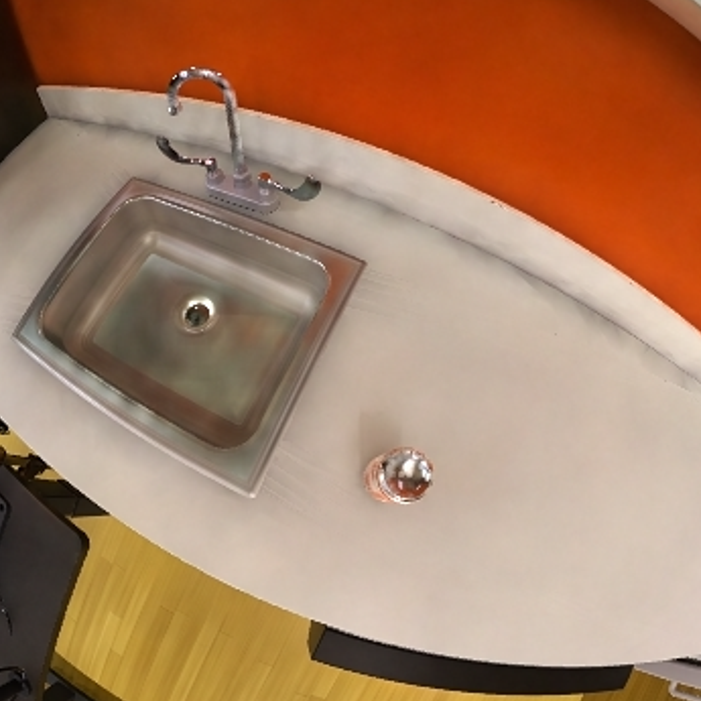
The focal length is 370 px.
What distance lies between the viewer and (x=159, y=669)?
86.7 centimetres

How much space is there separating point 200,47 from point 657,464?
1053mm

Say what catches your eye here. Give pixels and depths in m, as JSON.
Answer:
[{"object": "black panel", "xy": [336, 655], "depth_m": 0.353}, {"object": "faucet spout", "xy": [175, 86], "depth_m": 0.355}]

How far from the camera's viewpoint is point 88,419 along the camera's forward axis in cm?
40.2

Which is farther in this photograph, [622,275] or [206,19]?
[622,275]

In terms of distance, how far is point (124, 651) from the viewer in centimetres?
86.8

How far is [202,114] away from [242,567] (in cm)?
70.8

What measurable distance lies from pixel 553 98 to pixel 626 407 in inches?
19.96

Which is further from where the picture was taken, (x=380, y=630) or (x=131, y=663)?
(x=131, y=663)

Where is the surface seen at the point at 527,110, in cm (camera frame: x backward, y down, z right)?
(-34.7, -29.5, 21.5)

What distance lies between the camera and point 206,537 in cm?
37.6

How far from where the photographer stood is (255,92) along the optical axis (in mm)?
470

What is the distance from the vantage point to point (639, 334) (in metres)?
0.558

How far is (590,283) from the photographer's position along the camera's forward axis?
0.525m

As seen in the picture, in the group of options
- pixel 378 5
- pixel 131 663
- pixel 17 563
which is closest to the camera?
pixel 378 5

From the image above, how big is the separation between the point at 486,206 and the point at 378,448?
1.256 feet

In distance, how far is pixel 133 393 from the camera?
1.662 ft

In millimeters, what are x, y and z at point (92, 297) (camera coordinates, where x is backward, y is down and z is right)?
(-551, -94, -471)
